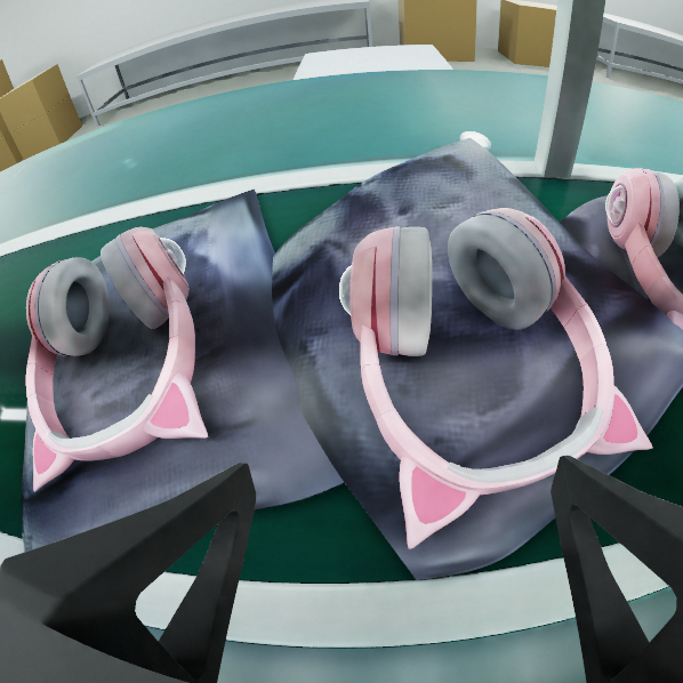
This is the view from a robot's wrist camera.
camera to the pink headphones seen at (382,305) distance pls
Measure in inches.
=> 9.6 in
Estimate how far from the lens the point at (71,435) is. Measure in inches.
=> 11.6 in
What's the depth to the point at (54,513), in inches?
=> 9.9 in
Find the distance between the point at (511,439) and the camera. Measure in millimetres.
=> 247 mm
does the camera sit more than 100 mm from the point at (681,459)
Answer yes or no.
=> yes
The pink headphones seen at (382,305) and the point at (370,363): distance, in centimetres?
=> 3.6 cm
